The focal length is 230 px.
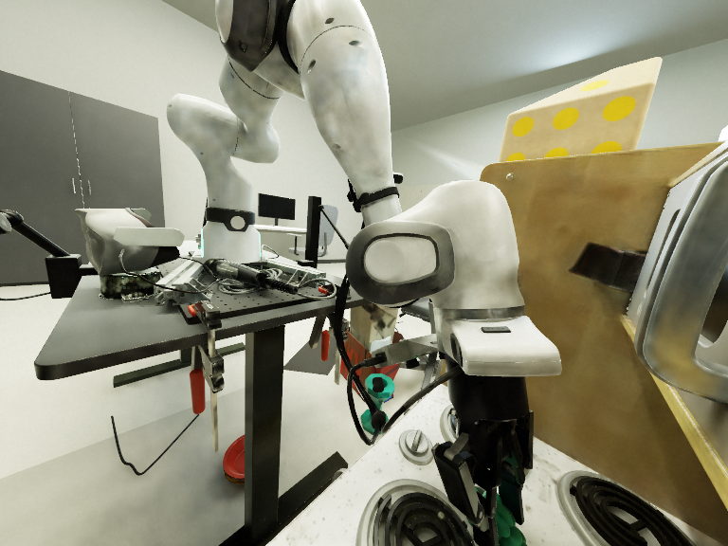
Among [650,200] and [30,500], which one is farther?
[30,500]

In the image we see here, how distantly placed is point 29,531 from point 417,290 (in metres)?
1.228

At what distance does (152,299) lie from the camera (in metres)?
0.452

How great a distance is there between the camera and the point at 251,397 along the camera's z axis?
523 millimetres

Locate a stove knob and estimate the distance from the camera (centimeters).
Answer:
(411, 442), 34.9 centimeters

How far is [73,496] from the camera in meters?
0.693

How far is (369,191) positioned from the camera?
34.8 centimetres

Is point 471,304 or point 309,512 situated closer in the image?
point 471,304

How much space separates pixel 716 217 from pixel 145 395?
1654 millimetres

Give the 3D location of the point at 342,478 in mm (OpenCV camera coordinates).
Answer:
(-28, 269, 300)

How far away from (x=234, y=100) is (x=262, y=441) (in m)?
0.770

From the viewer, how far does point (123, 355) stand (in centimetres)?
29.0

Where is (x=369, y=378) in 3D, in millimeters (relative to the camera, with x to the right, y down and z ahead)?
(24, 485, 1048)

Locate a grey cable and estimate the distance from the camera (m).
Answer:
[251,287], 0.516 m

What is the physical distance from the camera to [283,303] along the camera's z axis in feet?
1.574

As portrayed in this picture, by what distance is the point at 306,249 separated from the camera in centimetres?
96.2

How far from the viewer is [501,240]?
211 mm

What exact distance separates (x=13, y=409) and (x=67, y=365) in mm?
1387

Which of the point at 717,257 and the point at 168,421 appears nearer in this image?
the point at 717,257
